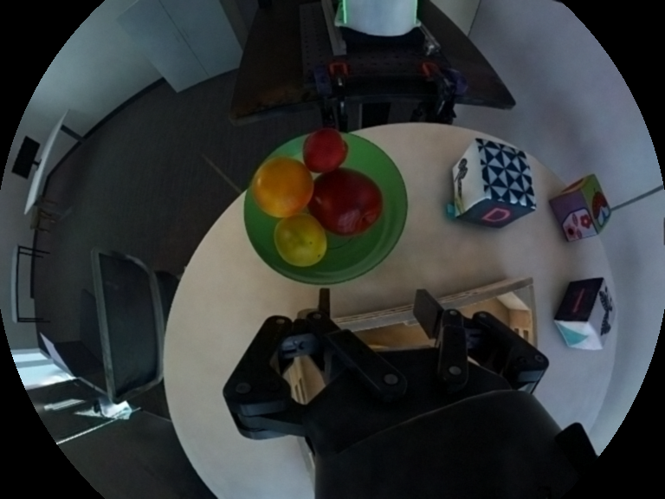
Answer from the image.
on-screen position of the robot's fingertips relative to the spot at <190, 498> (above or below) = above
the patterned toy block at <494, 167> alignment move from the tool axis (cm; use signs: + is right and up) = (+14.6, +11.5)
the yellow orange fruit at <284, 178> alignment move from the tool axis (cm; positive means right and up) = (-7.0, +9.0)
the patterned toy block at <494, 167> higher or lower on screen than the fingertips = higher
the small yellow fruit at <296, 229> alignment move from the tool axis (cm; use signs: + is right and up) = (-6.1, +4.5)
